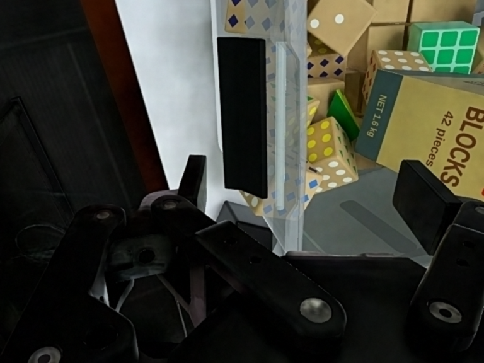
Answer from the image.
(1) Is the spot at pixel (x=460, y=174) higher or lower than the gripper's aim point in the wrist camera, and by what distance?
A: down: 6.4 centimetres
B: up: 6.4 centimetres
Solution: A
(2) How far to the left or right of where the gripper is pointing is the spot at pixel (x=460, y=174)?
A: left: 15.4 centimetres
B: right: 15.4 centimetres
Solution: B
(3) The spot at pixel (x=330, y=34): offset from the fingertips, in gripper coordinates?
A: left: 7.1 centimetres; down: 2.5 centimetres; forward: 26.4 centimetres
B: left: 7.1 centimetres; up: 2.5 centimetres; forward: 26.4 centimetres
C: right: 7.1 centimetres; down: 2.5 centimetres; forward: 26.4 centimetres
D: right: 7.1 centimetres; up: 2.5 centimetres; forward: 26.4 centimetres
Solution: D
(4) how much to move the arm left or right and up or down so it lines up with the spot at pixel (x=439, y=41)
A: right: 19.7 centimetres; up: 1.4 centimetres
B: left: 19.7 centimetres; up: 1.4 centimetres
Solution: A
